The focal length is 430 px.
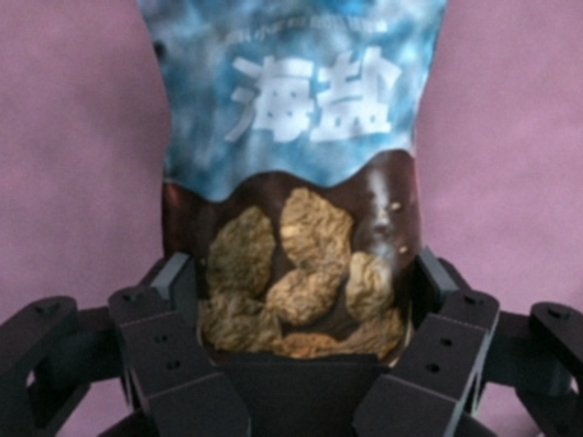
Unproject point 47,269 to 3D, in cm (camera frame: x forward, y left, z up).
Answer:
(19.7, 10.9, -2.3)

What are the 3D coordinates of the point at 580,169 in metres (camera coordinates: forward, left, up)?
(0.175, -0.121, 0.021)

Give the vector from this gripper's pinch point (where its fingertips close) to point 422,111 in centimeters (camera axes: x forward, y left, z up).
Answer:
(1.5, -4.8, 6.0)

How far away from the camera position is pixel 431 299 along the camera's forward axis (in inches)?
4.59

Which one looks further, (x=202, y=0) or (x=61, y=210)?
(x=61, y=210)

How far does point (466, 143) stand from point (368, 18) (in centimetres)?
7.9

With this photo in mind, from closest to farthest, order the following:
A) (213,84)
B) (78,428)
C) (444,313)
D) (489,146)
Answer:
1. (444,313)
2. (213,84)
3. (489,146)
4. (78,428)

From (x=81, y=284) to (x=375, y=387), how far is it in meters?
0.172

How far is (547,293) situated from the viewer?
0.193 m

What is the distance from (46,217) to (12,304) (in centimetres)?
4.8

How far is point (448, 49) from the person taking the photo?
0.162 meters

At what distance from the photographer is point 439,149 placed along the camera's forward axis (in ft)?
0.571

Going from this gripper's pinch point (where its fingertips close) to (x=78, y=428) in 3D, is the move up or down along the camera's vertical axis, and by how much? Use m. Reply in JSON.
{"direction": "down", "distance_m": 0.091}

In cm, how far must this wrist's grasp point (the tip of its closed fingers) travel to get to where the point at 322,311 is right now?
2.6

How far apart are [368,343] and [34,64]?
0.162 meters

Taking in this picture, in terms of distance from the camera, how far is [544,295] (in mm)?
193

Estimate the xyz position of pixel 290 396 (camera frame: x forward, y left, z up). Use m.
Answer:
(0.076, 0.000, -0.032)

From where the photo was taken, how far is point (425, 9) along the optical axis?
118 millimetres

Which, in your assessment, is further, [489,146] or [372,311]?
[489,146]

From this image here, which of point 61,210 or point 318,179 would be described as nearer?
point 318,179

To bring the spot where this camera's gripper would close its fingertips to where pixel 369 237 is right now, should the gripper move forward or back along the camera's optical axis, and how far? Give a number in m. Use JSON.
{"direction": "back", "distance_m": 0.030}

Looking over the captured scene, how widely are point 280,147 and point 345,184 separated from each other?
20 mm

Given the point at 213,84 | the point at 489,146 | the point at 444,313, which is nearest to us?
the point at 444,313

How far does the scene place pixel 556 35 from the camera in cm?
15.9

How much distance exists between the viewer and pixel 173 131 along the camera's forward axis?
0.130 m

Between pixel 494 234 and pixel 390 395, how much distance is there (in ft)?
0.469

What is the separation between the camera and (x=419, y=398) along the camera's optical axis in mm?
63
